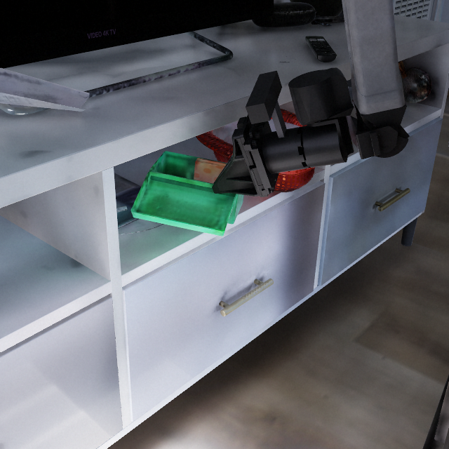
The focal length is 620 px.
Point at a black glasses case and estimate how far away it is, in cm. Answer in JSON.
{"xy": [292, 13], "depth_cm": 138.4}
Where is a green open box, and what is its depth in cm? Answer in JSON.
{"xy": [179, 201], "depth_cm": 91.9}
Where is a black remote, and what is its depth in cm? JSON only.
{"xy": [320, 47], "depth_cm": 119.0}
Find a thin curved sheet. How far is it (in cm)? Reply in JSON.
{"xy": [14, 90], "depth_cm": 88.1}
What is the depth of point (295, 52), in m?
1.214
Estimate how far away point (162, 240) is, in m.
0.968
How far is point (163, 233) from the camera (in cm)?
98.9
